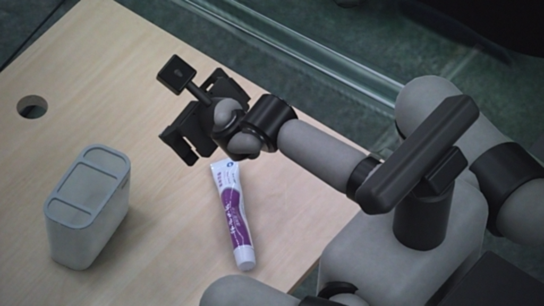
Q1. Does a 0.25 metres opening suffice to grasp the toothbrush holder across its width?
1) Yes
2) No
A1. 1)

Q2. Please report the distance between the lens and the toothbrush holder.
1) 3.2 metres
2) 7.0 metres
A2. 1)

